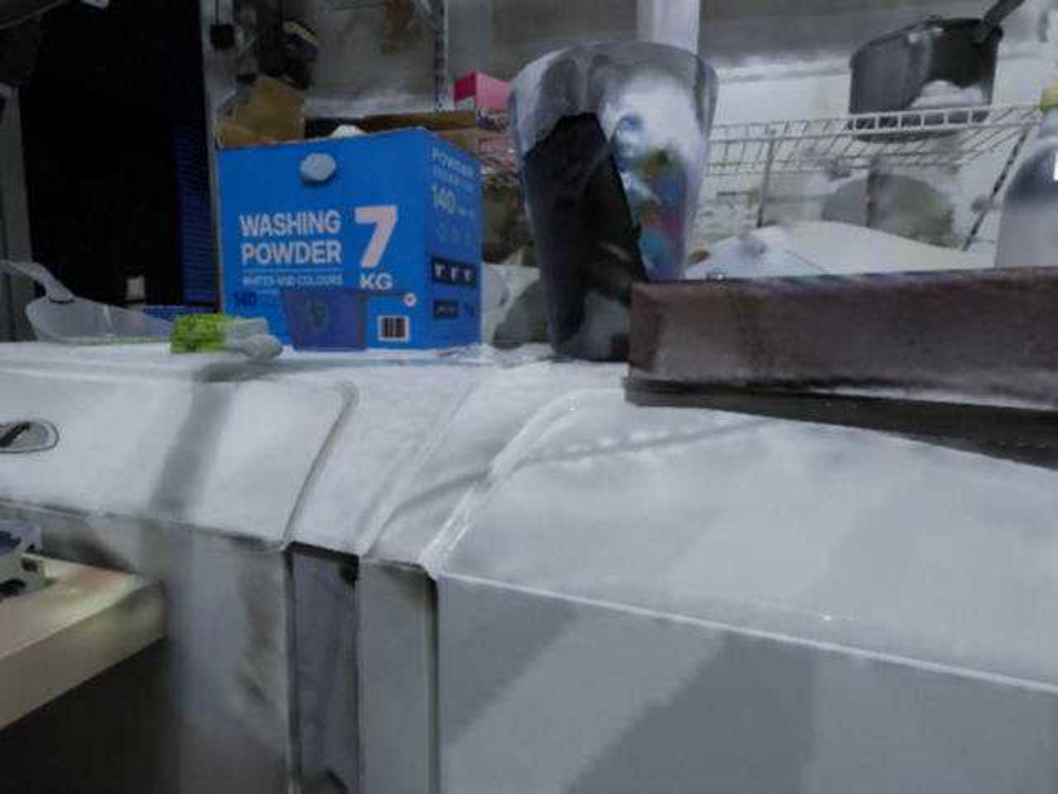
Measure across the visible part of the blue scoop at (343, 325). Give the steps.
Physical size ≈ 6.5 cm
Opposite edges: (343, 287), (343, 352)
Size in pixels = 352 − 287 = 65 px
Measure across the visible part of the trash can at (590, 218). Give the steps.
Physical size ≈ 25.7 cm
Opposite edges: (566, 357), (622, 39)
Size in pixels = √((622 − 566)² + (357 − 39)²) = 323 px
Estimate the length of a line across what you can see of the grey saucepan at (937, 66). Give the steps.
Physical size ≈ 10.0 cm
Opposite edges: (935, 25), (940, 108)
Size in pixels = √((940 − 935)² + (108 − 25)²) = 83 px
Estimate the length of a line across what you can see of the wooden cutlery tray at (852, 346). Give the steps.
Physical size ≈ 6.1 cm
Opposite edges: (843, 274), (843, 393)
Size in pixels = 393 − 274 = 119 px
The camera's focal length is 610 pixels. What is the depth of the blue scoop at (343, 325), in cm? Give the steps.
Distance from the camera = focal length × physical size ÷ size in pixels = 610 × 6.5 ÷ 65 = 61.0 cm
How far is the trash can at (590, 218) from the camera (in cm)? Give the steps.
Distance from the camera = focal length × physical size ÷ size in pixels = 610 × 25.7 ÷ 323 = 48.5 cm
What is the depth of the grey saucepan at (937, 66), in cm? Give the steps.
Distance from the camera = focal length × physical size ÷ size in pixels = 610 × 10.0 ÷ 83 = 73.5 cm
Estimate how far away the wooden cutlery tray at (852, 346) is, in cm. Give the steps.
Distance from the camera = focal length × physical size ÷ size in pixels = 610 × 6.1 ÷ 119 = 31.3 cm
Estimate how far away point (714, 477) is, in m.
0.318
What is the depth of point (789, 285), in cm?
32.8
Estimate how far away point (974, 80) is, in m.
0.756
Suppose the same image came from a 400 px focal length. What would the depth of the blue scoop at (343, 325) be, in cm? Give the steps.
Distance from the camera = focal length × physical size ÷ size in pixels = 400 × 6.5 ÷ 65 = 40.0 cm
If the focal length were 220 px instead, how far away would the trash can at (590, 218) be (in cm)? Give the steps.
Distance from the camera = focal length × physical size ÷ size in pixels = 220 × 25.7 ÷ 323 = 17.5 cm
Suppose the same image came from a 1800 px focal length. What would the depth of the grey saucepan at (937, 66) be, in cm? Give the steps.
Distance from the camera = focal length × physical size ÷ size in pixels = 1800 × 10.0 ÷ 83 = 216.9 cm
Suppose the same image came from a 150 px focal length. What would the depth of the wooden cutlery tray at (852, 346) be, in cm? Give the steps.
Distance from the camera = focal length × physical size ÷ size in pixels = 150 × 6.1 ÷ 119 = 7.7 cm
